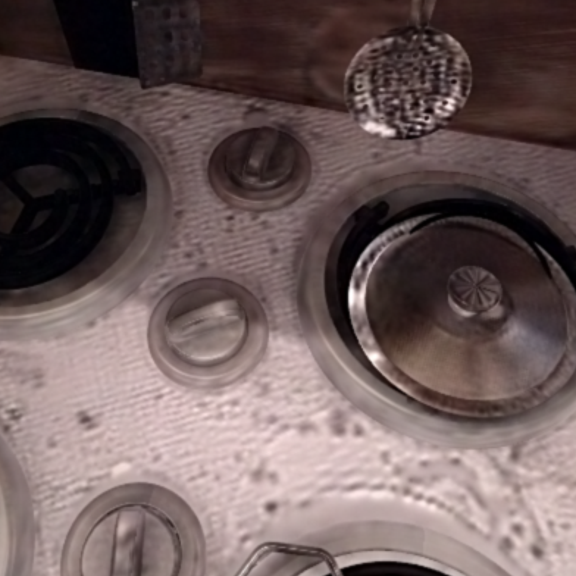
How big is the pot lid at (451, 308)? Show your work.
Physical size ≈ 9.4 cm
Endpoints: (358, 261), (574, 370)
Apparent size = sqrt((574 - 358)^2 + (370 - 261)^2) = 242 px
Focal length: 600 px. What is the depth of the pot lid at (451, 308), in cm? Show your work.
Depth = focal length * physical size / apparent size = 600 * 9.4 / 242 = 23.3 cm
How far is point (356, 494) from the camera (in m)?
0.232
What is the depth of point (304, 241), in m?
0.290
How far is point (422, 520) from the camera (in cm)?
22.7
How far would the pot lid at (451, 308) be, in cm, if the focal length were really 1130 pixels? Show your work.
Depth = focal length * physical size / apparent size = 1130 * 9.4 / 242 = 43.9 cm
